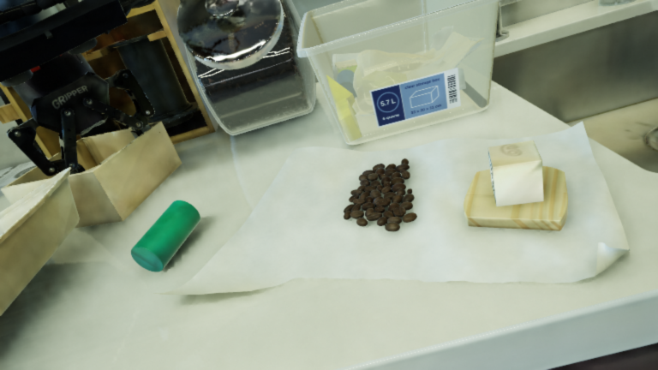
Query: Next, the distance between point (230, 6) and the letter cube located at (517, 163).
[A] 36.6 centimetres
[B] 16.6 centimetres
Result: A
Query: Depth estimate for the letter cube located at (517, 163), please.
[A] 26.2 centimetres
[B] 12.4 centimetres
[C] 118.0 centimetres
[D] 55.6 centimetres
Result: A
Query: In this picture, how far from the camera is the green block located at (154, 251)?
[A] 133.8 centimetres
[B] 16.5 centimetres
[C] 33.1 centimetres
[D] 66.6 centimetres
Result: C
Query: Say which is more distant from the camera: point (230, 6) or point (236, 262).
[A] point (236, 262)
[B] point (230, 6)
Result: B
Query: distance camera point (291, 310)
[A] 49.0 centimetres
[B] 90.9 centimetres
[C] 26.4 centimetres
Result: C
